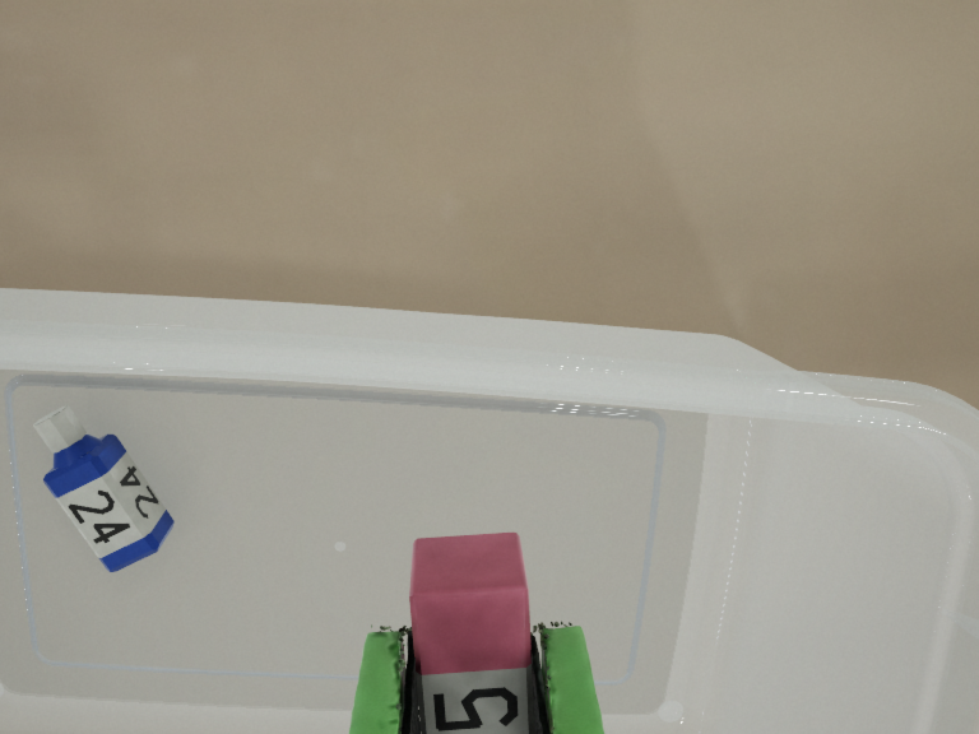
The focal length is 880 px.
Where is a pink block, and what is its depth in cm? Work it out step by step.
Pixel: (467, 688)
Edge pixels: (413, 637), (530, 632)
Size in pixels = √((530 - 413)² + (637 - 632)²) = 117 px
Physical size ≈ 1.9 cm
Depth = focal length × physical size / size in pixels = 880 × 1.9 / 117 = 14.3 cm
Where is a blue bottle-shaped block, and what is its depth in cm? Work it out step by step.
Pixel: (116, 503)
Edge pixels: (49, 414), (146, 556)
Size in pixels = √((146 - 49)² + (556 - 414)²) = 172 px
Physical size ≈ 5.4 cm
Depth = focal length × physical size / size in pixels = 880 × 5.4 / 172 = 27.6 cm
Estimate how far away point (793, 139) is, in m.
0.276
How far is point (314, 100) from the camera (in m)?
0.266
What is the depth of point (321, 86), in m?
0.265
